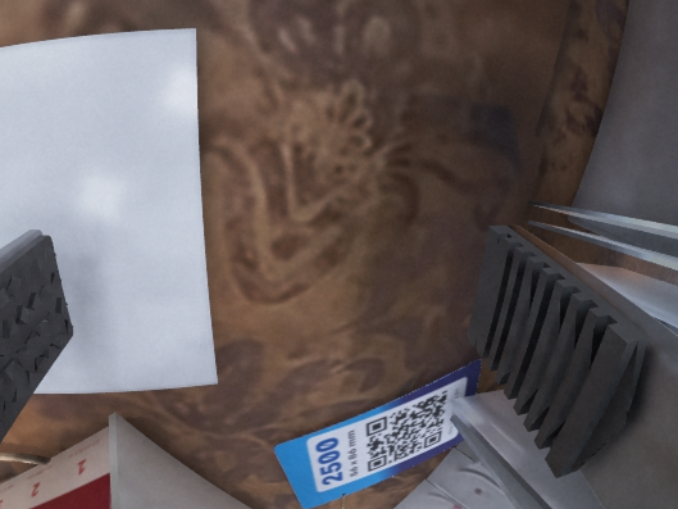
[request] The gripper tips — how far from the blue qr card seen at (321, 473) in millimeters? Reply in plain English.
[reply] Straight-line range from the fingertips to the blue qr card seen at (321, 473): 116 mm.
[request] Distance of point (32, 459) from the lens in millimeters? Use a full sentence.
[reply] From the viewpoint of this photo, point (32, 459) is 105 mm away.
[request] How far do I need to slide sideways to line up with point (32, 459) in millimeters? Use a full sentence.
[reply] The left-right offset of point (32, 459) with respect to the end effector is 86 mm to the left.
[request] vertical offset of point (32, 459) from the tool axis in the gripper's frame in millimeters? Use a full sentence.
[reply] The vertical component of point (32, 459)'s offset from the gripper axis, in the wrist image, is 81 mm down.
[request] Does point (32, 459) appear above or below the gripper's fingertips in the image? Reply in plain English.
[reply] Point (32, 459) appears below the gripper's fingertips in the image.
